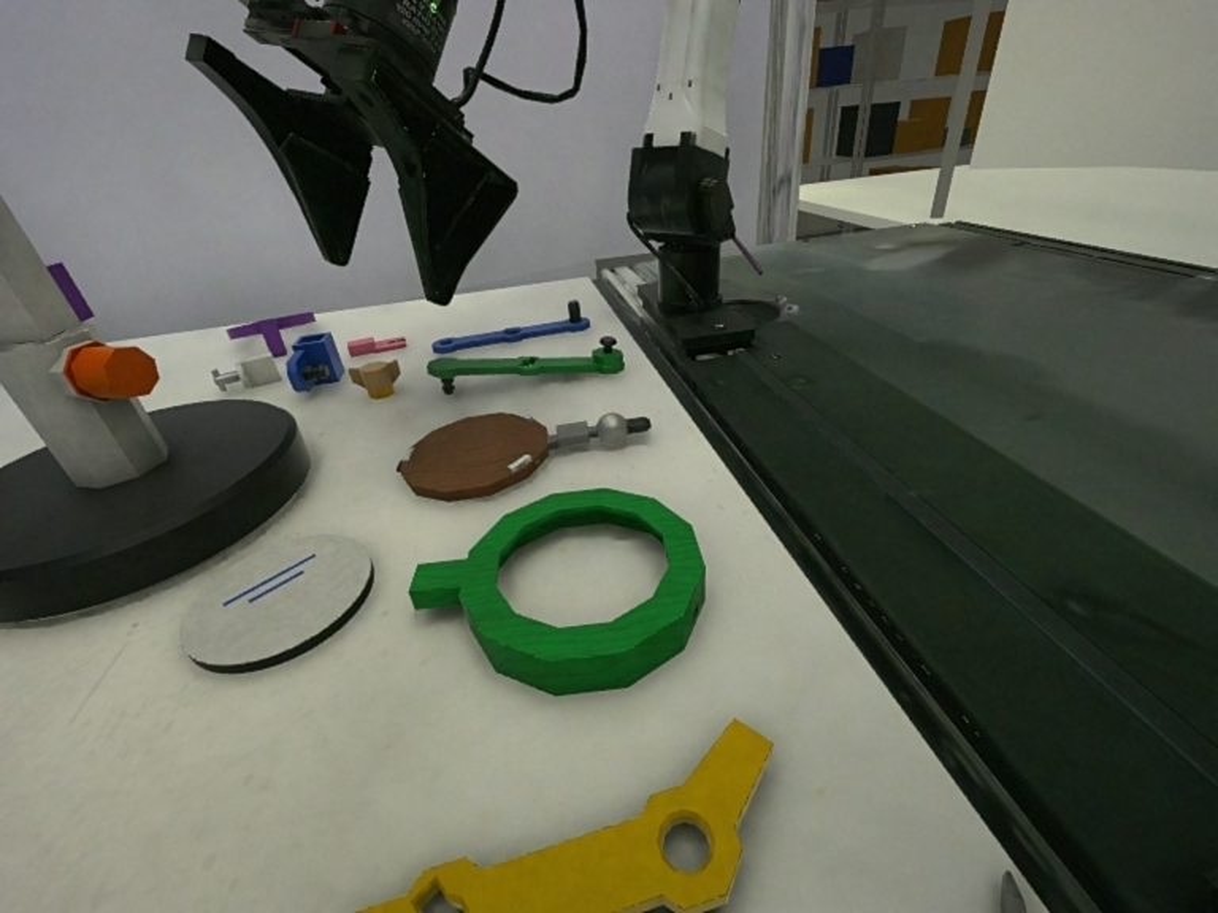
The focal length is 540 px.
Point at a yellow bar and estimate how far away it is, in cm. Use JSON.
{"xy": [525, 882], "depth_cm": 15.0}
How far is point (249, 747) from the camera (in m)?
0.203
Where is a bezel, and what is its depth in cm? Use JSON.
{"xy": [459, 580], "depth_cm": 23.8}
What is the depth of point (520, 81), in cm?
69.4
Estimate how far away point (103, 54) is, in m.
0.613
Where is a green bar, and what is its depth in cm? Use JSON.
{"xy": [440, 366], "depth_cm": 44.2}
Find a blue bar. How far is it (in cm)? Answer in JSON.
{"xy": [467, 343], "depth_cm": 55.2}
